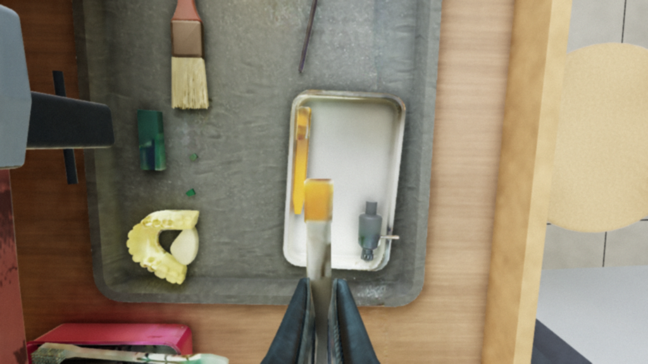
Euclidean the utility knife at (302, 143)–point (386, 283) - 151 mm
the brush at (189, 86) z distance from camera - 253 mm
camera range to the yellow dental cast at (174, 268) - 269 mm
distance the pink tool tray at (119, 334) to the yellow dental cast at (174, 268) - 74 mm
